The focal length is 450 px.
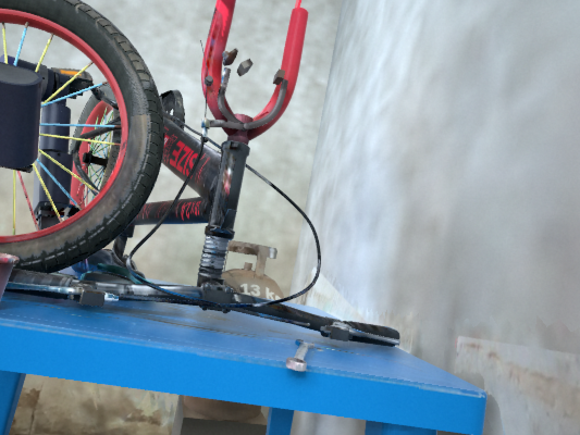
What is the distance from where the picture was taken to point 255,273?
1462mm

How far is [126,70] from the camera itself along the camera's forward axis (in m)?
0.66

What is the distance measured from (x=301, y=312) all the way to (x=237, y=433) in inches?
36.14

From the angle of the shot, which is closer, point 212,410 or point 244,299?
point 244,299

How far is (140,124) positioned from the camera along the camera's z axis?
65.8 cm

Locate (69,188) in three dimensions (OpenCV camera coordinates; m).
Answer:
(-0.363, -0.047, 0.725)

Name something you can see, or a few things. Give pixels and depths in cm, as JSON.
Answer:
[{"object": "bicycle wheel", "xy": [140, 106], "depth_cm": 65.9}]

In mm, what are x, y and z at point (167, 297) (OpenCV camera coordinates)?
(-163, 106, 587)

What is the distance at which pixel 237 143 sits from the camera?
0.66 metres

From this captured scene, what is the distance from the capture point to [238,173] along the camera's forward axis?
66.7 cm

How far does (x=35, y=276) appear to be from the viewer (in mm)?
555

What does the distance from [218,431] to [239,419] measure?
0.07 metres

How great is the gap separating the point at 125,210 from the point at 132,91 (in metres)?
0.18

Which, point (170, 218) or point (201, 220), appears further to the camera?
point (170, 218)

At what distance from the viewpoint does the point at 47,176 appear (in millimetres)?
704

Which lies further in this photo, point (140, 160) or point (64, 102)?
point (64, 102)

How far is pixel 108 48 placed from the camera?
65.2cm

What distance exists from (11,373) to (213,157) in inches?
30.82
